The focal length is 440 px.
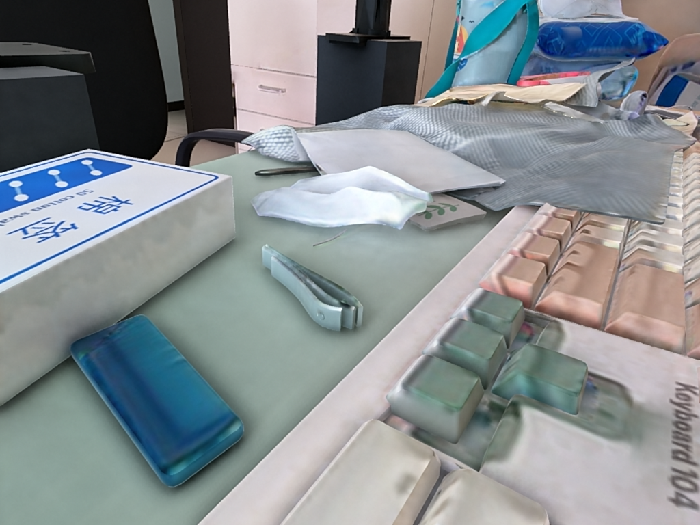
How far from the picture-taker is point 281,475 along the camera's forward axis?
3.15 inches

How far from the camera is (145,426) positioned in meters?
0.100

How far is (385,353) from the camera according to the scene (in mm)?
112

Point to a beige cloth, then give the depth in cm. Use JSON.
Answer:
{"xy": [562, 95], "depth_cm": 43.5}

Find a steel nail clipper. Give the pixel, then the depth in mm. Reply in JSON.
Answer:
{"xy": [317, 293], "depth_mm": 147}

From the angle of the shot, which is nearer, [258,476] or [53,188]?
[258,476]

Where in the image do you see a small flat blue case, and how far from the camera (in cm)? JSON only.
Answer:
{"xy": [172, 387], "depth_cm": 11.0}

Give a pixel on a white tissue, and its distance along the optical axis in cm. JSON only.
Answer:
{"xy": [397, 202], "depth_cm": 19.3}

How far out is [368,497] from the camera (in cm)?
7.2

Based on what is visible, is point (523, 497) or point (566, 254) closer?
point (523, 497)

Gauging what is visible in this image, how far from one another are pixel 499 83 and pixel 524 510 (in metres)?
0.553

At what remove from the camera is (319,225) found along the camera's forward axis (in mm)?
204

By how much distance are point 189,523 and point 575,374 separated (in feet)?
0.286

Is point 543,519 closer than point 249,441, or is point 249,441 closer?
point 543,519

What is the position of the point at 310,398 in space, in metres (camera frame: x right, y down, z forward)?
(-0.010, 0.036, 0.117)

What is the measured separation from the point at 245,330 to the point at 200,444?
0.047m

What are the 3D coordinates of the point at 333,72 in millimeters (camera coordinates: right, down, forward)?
(-29, -341, 795)

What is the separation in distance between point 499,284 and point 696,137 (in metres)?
0.382

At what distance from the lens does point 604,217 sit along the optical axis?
0.190 meters

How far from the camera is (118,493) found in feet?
0.300

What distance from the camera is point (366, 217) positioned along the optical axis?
19.7cm
